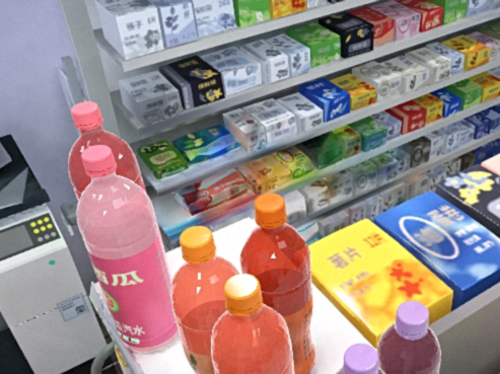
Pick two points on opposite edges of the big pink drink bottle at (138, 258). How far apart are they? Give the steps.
True span ~ 8.0 cm
Edges: (95, 272), (164, 250)
Span in pixels = sqrt((164 - 95)**2 + (272 - 250)**2) = 72 px
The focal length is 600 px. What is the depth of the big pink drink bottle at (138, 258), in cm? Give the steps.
Distance from the camera = focal length * true span / span in pixels = 600 * 8.0 / 72 = 66.7 cm
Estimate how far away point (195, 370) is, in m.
0.635
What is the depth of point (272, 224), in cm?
58.7
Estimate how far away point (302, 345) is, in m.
0.696
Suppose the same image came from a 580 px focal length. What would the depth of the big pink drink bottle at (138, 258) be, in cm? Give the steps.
Distance from the camera = focal length * true span / span in pixels = 580 * 8.0 / 72 = 64.4 cm
